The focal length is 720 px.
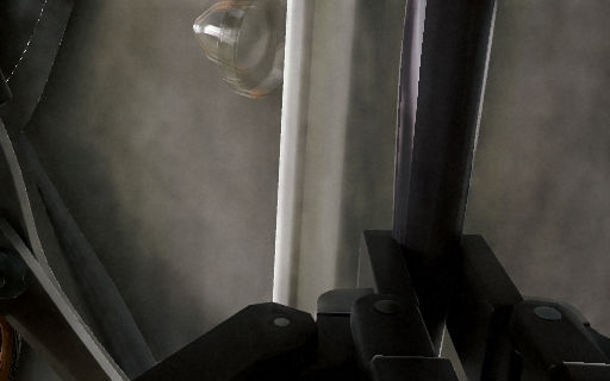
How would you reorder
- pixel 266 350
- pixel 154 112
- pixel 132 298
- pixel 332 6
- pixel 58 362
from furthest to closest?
pixel 132 298
pixel 154 112
pixel 58 362
pixel 332 6
pixel 266 350

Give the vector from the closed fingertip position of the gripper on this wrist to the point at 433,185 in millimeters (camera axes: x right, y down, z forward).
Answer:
(0, -20, -20)

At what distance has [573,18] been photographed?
0.182 meters

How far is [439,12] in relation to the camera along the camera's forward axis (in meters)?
0.138

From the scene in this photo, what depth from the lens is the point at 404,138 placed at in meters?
0.150

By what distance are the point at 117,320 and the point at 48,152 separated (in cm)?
5.6

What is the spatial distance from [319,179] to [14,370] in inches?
5.32

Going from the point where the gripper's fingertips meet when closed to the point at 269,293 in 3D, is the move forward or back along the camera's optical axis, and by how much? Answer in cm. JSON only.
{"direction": "forward", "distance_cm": 5.1}

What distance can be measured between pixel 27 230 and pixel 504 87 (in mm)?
126

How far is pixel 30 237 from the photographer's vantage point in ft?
0.575

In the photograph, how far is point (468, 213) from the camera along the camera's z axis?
0.203 meters

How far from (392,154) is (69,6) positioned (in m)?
0.097

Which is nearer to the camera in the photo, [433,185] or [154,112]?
[433,185]

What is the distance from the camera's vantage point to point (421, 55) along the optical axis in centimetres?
14.2

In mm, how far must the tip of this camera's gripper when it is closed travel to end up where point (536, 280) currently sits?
52

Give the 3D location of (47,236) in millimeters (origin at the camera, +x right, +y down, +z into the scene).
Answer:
(-83, 15, 232)

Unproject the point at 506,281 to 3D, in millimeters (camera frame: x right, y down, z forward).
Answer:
(40, 18, 144)

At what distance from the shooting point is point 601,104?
0.187 metres

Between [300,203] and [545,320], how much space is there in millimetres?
61

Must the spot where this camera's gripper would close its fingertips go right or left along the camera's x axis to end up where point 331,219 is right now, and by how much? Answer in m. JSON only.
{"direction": "left", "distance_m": 0.019}

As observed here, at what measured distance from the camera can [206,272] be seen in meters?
0.224

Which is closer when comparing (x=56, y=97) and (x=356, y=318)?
(x=356, y=318)

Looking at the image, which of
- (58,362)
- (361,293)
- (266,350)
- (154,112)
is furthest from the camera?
(154,112)

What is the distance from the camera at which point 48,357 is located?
19.0cm

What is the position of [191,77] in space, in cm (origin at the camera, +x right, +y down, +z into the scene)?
(-3.2, -3.2, 20.6)

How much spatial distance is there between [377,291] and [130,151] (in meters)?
0.107

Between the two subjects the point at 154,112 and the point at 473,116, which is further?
the point at 154,112
